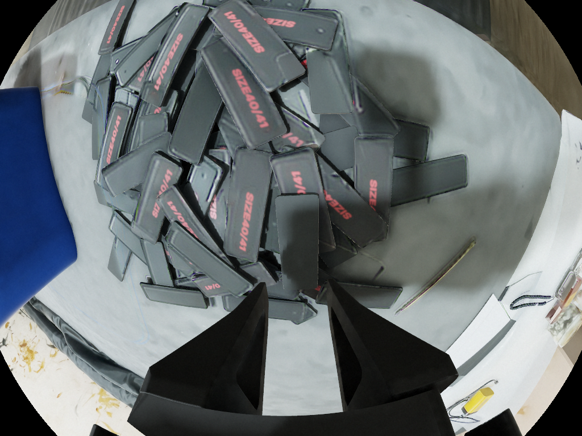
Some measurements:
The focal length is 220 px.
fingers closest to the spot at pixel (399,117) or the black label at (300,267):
the black label at (300,267)
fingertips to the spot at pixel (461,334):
right: 193 mm, down: 113 mm, forward: 15 mm
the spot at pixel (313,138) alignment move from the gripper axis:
right: 9 mm, up: 73 mm
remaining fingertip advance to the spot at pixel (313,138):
34 mm
